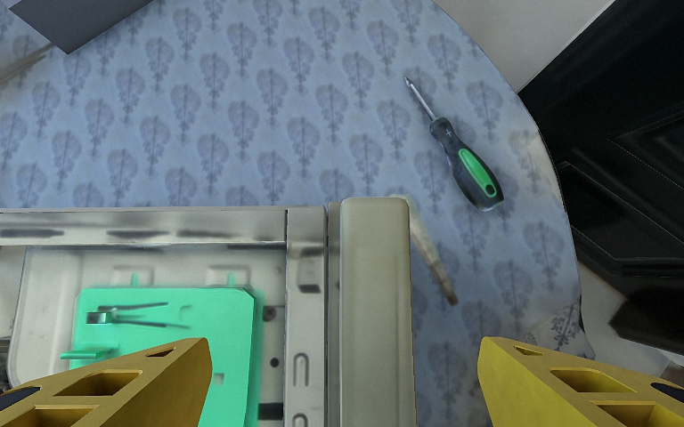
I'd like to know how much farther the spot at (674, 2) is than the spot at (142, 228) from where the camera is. 18.1cm
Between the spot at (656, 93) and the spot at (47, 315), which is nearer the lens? The spot at (47, 315)
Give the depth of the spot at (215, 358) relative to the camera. 13.6cm
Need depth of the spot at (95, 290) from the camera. 14.3cm
